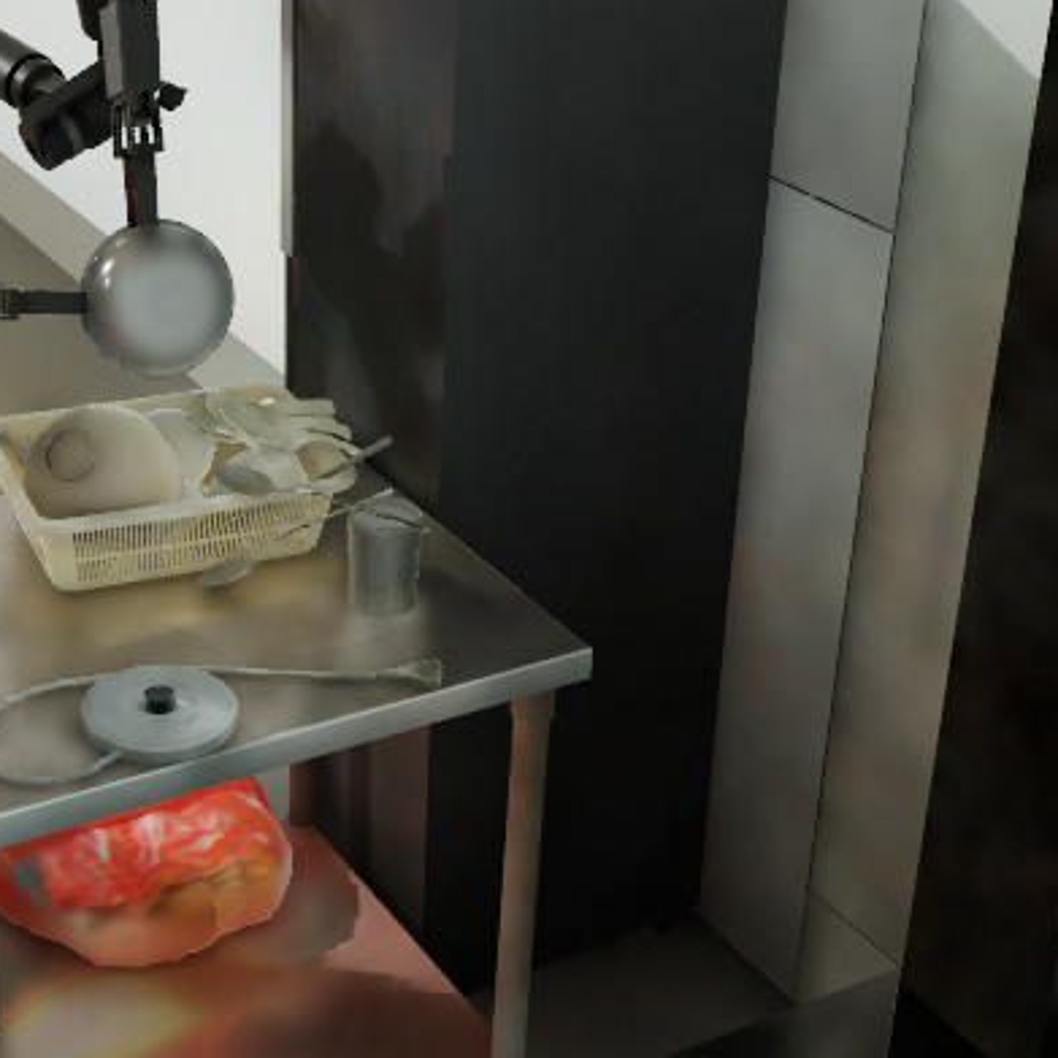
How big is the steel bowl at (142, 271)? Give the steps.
Real size ≈ 15.9 cm
Edge pixels: (151, 227), (164, 378)
Size in pixels = √((164 − 151)² + (378 − 227)²) = 152 px
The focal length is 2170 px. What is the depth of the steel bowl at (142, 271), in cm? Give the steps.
Distance = focal length × real size ÷ size in pixels = 2170 × 15.9 ÷ 152 = 227.0 cm
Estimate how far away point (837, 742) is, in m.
2.741
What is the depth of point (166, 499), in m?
2.359
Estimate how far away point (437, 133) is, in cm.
238.1
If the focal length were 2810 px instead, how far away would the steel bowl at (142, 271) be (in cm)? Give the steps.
Distance = focal length × real size ÷ size in pixels = 2810 × 15.9 ÷ 152 = 293.9 cm
